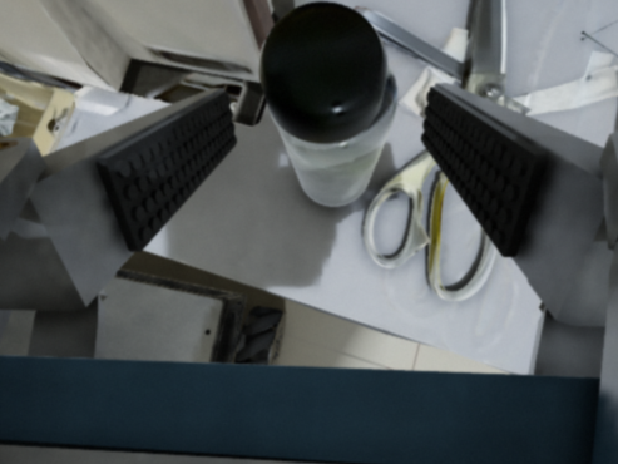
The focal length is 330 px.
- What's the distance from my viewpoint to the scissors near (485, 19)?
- 7.9 in.
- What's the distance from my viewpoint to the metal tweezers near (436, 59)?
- 8.1 in.
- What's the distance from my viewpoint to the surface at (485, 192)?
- 2.6 in.
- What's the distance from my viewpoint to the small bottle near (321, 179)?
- 5.7 in.
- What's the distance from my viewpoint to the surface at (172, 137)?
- 3.1 in.
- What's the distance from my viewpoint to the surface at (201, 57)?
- 7.4 in.
